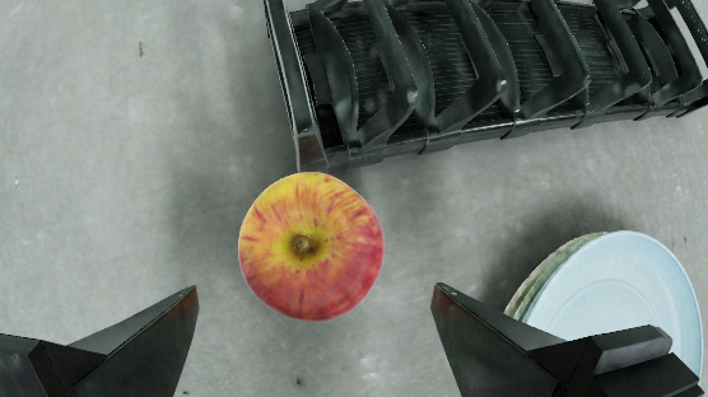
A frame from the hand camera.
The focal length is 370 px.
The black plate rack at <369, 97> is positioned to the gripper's right.
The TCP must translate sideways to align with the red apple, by 0.008 m right.
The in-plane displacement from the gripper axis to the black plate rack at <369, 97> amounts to 0.035 m right and 0.070 m up.
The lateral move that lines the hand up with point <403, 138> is 0.050 m right.
